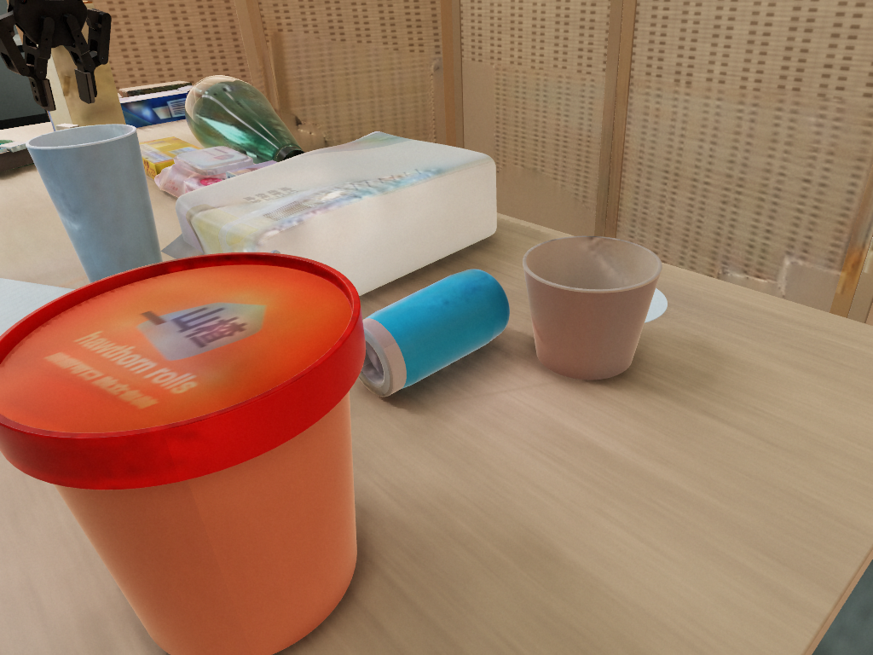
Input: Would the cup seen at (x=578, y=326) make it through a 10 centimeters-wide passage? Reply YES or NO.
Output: YES
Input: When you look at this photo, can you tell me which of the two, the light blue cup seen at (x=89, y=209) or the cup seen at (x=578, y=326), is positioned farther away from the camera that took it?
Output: The light blue cup
